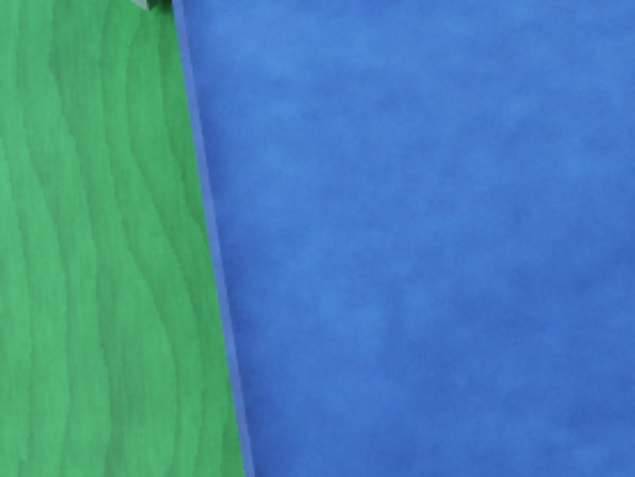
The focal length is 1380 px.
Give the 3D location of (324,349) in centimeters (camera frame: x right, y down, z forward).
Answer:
(0.1, 1.0, 12.9)

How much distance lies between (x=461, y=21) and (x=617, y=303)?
0.030 metres

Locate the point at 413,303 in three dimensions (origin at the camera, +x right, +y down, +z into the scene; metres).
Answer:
(0.009, 0.006, 0.129)

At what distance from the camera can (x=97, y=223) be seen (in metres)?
0.171

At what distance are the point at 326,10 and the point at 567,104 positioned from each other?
24 millimetres

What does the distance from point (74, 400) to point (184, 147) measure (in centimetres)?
3.4

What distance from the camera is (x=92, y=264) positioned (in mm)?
170

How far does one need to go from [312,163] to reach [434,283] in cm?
1.6

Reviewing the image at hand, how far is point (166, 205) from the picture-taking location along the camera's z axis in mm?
167

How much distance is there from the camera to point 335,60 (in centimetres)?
13.1

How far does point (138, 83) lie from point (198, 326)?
32 millimetres

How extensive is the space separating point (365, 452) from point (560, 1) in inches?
1.78

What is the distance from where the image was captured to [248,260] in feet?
0.428

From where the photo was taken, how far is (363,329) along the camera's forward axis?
12.9 centimetres

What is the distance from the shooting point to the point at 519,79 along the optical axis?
130 millimetres

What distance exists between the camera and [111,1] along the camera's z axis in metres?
0.175

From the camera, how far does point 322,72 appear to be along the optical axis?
131 mm

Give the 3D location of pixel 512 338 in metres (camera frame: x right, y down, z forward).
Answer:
(0.018, 0.009, 0.128)
